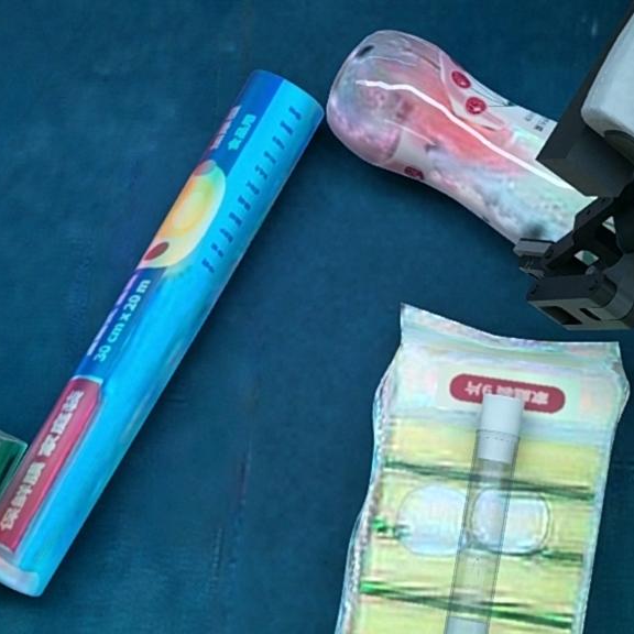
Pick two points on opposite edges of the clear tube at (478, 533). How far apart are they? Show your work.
True size ≈ 2.0 cm
Endpoints: (460, 530), (503, 537)
Apparent size = sqrt((503 - 460)^2 + (537 - 530)^2) = 44 px
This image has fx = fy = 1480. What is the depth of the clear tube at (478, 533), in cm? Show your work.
Depth = focal length * true size / apparent size = 1480 * 2.0 / 44 = 67.3 cm
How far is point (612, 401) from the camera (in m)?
0.706
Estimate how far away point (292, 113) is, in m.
0.772
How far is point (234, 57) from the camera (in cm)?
82.3
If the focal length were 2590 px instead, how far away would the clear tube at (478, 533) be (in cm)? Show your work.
Depth = focal length * true size / apparent size = 2590 * 2.0 / 44 = 117.7 cm
